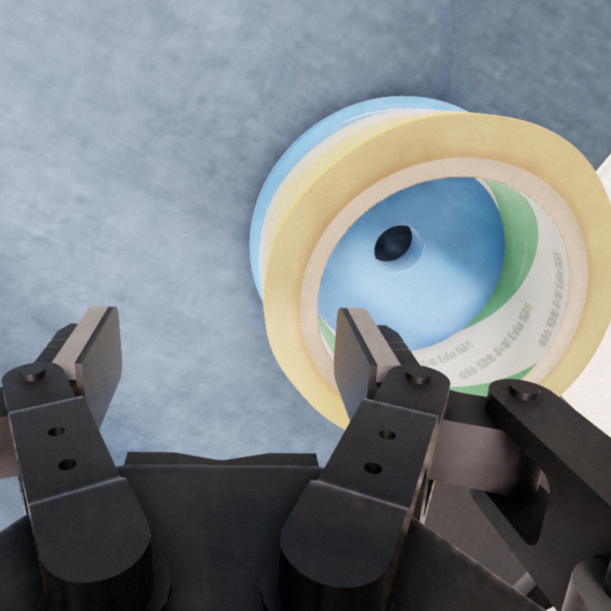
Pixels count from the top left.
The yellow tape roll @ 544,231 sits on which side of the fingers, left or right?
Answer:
right
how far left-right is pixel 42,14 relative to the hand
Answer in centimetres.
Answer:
left by 6.8 cm
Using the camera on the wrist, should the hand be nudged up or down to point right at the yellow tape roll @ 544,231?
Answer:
up
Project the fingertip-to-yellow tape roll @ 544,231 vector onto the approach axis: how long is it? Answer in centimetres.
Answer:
3.1 cm
